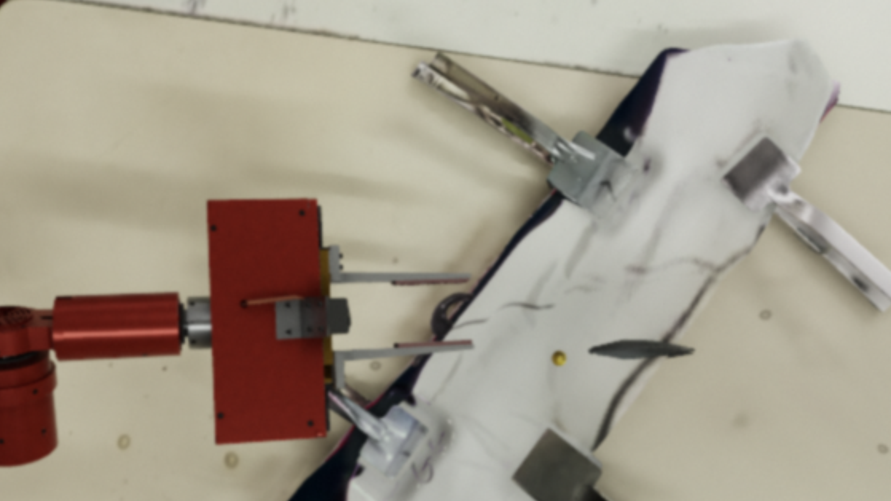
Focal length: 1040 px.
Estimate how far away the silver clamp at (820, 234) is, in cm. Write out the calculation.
Actual size ~ 17.4 cm
Endpoints: (742, 156), (890, 304)
Apparent size = sqrt((890 - 742)**2 + (304 - 156)**2) = 209 px
Distance = focal length * actual size / apparent size = 1040 * 17.4 / 209 = 86.6 cm
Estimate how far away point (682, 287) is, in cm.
81.5
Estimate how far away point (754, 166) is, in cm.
83.1
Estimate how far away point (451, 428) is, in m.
0.835
